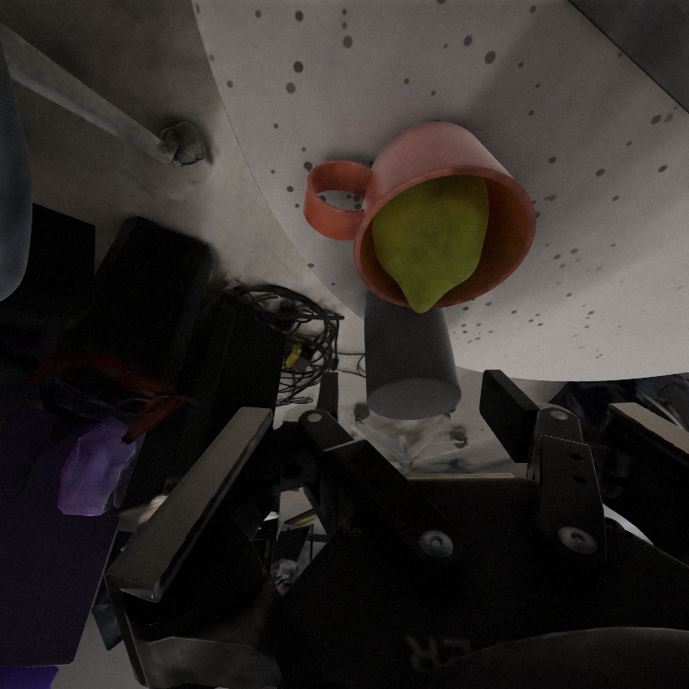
1. In three-dimensional space, how far apart are the spot at pixel column 4, row 212 and the spot at pixel column 228, row 613?
360 mm.
2. Which is further off, the spot at pixel column 228, row 613 or the spot at pixel column 480, row 494?
The spot at pixel column 480, row 494.
3. Estimate how far the spot at pixel column 480, row 494 lies from the spot at pixel column 184, row 501 in the physical scene.
66 mm.
4. By how much does the camera's distance to the spot at pixel column 4, row 212 exceed its distance to the spot at pixel column 140, row 579?
224 mm.
5. Given the spot at pixel column 237, row 449 and the spot at pixel column 129, row 345, return the one farther from the camera.
The spot at pixel column 129, row 345.
6. In the actual world, the spot at pixel column 129, row 345 is how far from the spot at pixel column 237, row 449?
663 mm.
